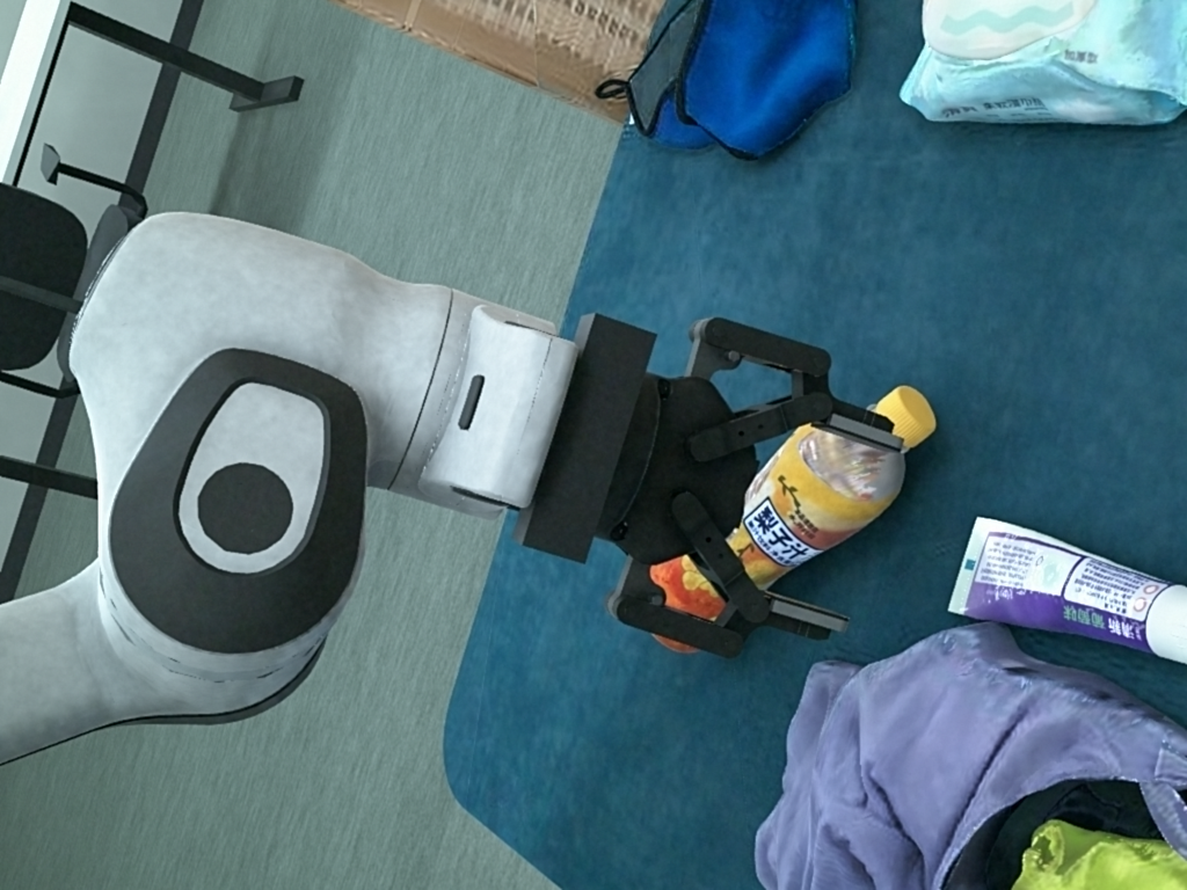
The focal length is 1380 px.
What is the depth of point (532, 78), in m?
1.157
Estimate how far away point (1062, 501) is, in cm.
67.9
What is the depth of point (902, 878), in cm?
61.8
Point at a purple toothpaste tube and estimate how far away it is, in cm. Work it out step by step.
Position in the image: (1034, 591)
Opposite edges: (1053, 631), (1077, 548)
Span in the image = sqrt((1077 - 1053)**2 + (631 - 548)**2) = 86 px
True span ~ 4.0 cm
Distance = focal length * true span / span in the image = 1380 * 4.0 / 86 = 64.2 cm
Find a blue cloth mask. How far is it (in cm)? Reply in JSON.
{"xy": [752, 82], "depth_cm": 93.5}
